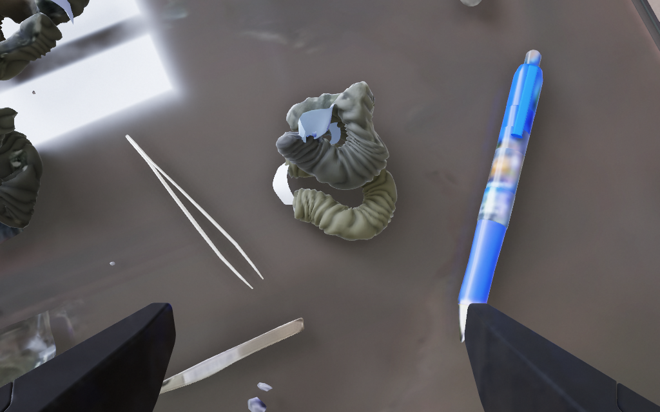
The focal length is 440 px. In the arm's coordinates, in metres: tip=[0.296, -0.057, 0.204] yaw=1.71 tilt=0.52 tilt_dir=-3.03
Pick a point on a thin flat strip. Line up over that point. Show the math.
Thin flat strip: at (229, 357)
Where the gripper would land: (321, 301)
Error right in the image ≈ -0.043 m
Error up in the image ≈ -0.025 m
Image right, in the arm's axes = (cos(yaw), sin(yaw)) = (cos(1.71), sin(1.71)) = (-0.139, 0.990)
Image up, in the arm's axes = (-sin(yaw), cos(yaw)) = (-0.990, -0.139)
Move = error right · image right + error up · image up = -0.043 · (-0.139, 0.990) + (-0.025) · (-0.990, -0.139) = (0.031, -0.039) m
Target = tip + move = (0.296, -0.057) + (0.031, -0.039) = (0.327, -0.096) m
Length of the move = √(0.031² + (-0.039)²) = 0.050 m
Lined up before the move (within 0.02 m)? 0.050 ≥ 0.02, so no
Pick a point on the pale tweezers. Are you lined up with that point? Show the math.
Pale tweezers: at (158, 175)
Where the gripper would land: (321, 301)
Error right in the image ≈ -0.080 m
Error up in the image ≈ 0.062 m
Image right, in the arm's axes = (cos(yaw), sin(yaw)) = (cos(1.71), sin(1.71)) = (-0.139, 0.990)
Image up, in the arm's axes = (-sin(yaw), cos(yaw)) = (-0.990, -0.139)
Move = error right · image right + error up · image up = -0.080 · (-0.139, 0.990) + 0.062 · (-0.990, -0.139) = (-0.050, -0.088) m
Target = tip + move = (0.296, -0.057) + (-0.050, -0.088) = (0.246, -0.145) m
Length of the move = √((-0.050)² + (-0.088)²) = 0.101 m
Lined up (within 0.02 m)? 0.101 ≥ 0.02, so no
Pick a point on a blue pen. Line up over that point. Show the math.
Blue pen: at (511, 159)
Where the gripper would land: (321, 301)
Error right in the image ≈ 0.093 m
Error up in the image ≈ 0.069 m
Image right, in the arm's axes = (cos(yaw), sin(yaw)) = (cos(1.71), sin(1.71)) = (-0.139, 0.990)
Image up, in the arm's axes = (-sin(yaw), cos(yaw)) = (-0.990, -0.139)
Move = error right · image right + error up · image up = 0.093 · (-0.139, 0.990) + 0.069 · (-0.990, -0.139) = (-0.081, 0.082) m
Target = tip + move = (0.296, -0.057) + (-0.081, 0.082) = (0.215, 0.025) m
Length of the move = √((-0.081)² + 0.082²) = 0.115 m
Lined up before the move (within 0.02 m)? 0.115 ≥ 0.02, so no
